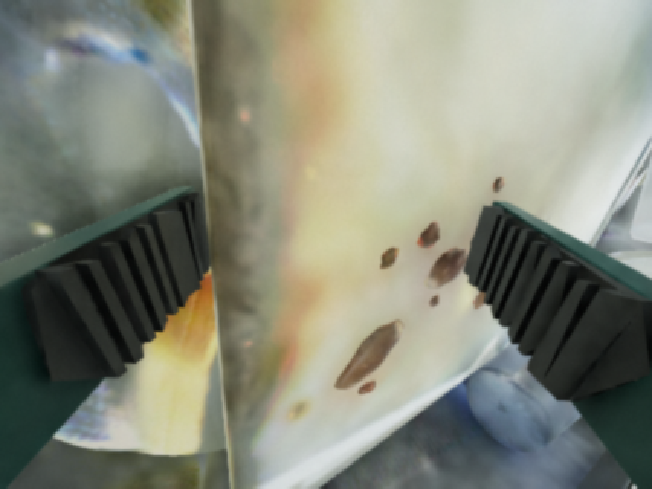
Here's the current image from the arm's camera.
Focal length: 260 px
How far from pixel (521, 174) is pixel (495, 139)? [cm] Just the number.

3.4

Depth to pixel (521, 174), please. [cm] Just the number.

11.1

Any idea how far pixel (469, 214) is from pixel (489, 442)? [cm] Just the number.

21.3

